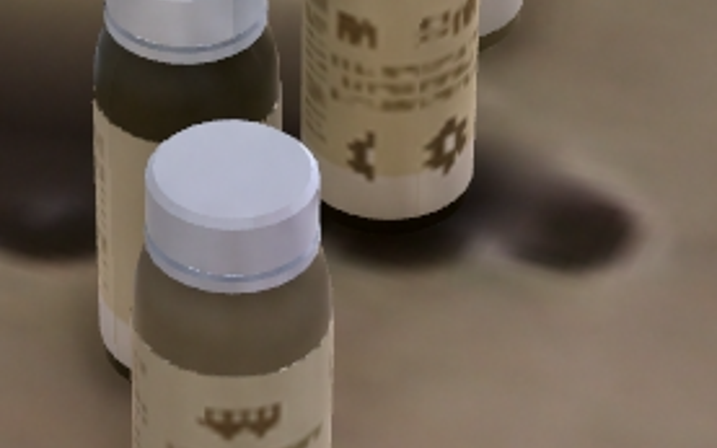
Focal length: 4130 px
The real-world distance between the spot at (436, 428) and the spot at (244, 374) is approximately 10 centimeters.
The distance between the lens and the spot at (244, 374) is 78 centimeters.
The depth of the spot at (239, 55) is 83 centimeters.
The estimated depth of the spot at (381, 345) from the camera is 89 centimeters.
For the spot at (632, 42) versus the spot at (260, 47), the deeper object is the spot at (632, 42).
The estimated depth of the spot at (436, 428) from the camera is 87 centimeters.
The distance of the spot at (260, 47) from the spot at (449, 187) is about 10 centimeters.
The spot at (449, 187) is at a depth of 92 centimeters.
